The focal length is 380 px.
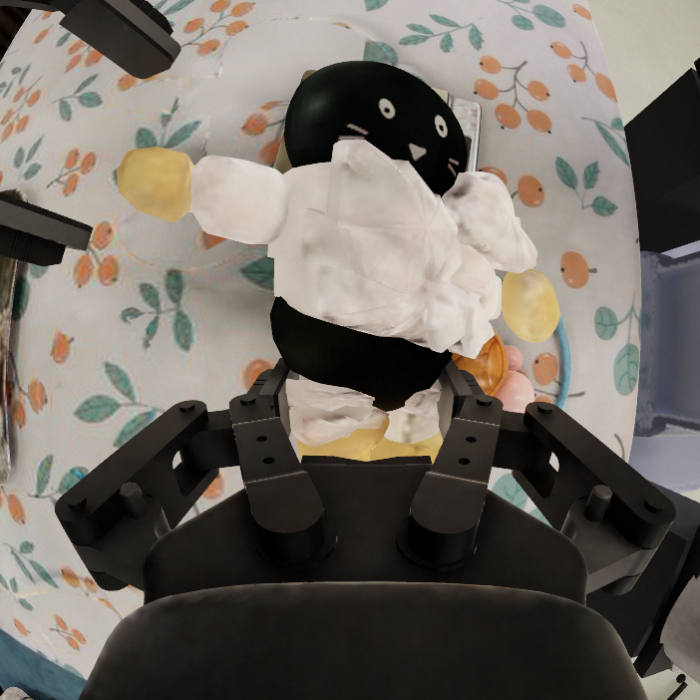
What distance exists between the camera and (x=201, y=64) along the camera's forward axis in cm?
22.9

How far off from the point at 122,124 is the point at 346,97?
0.782 feet

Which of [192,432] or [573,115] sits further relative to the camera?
[573,115]

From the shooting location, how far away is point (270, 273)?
226 millimetres

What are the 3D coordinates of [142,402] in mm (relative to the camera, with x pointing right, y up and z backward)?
(-140, -36, -228)

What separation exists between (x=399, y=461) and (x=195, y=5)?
406 millimetres

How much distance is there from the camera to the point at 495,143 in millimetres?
222

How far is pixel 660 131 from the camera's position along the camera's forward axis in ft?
0.98

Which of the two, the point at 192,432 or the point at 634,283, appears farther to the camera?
the point at 634,283

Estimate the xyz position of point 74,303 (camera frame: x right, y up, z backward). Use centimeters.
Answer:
(-20.5, 3.3, -23.0)

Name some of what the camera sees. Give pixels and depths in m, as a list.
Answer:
- blue ring (561,338): 0.216 m
- black white plush toy (343,230): 0.106 m

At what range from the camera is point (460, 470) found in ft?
0.24

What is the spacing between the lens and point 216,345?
0.744ft

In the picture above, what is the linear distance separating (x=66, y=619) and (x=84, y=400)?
0.793 ft

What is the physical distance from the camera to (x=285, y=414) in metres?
0.13

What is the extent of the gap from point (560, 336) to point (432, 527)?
20.5 centimetres

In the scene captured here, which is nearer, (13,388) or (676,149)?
(13,388)

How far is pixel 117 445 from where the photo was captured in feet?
0.75
